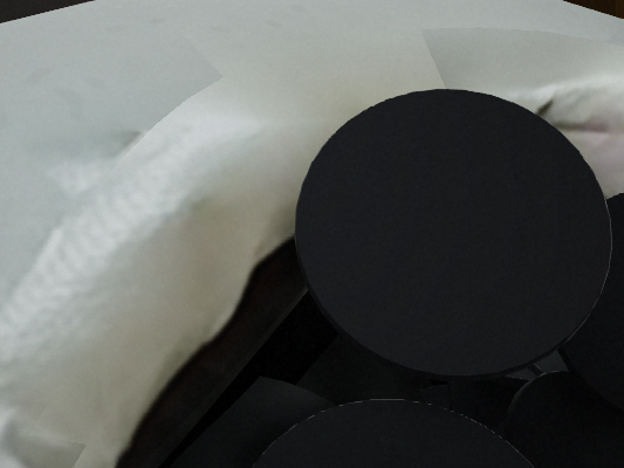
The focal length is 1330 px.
The estimated depth of the disc at (479, 291) from the camera is 31.0 centimeters.
The direct distance between the disc at (479, 291) and the spot at pixel (134, 215) works out to 8.2 centimeters.
Looking through the camera, the spot at pixel (502, 249) is about 31.5 centimeters away.
Of the spot at pixel (230, 410) and the spot at pixel (405, 0), the lower depth value goes to the spot at pixel (230, 410).
